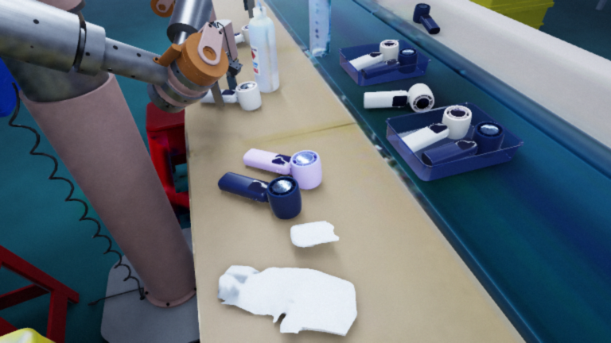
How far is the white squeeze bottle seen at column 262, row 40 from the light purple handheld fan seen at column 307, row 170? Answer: 39.4 centimeters
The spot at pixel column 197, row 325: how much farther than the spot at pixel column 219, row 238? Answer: 56.0 centimeters
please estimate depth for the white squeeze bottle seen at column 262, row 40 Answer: 80.8 centimeters
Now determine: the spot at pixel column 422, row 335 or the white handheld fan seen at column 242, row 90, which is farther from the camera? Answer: The white handheld fan seen at column 242, row 90
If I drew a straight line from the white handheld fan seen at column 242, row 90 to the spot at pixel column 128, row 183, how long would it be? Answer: 35.5 centimeters
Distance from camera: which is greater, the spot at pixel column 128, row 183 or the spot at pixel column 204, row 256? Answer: The spot at pixel column 128, row 183
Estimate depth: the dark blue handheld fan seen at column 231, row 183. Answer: 60.6 centimeters
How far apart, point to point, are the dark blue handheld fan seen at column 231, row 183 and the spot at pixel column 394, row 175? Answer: 30.7 centimeters
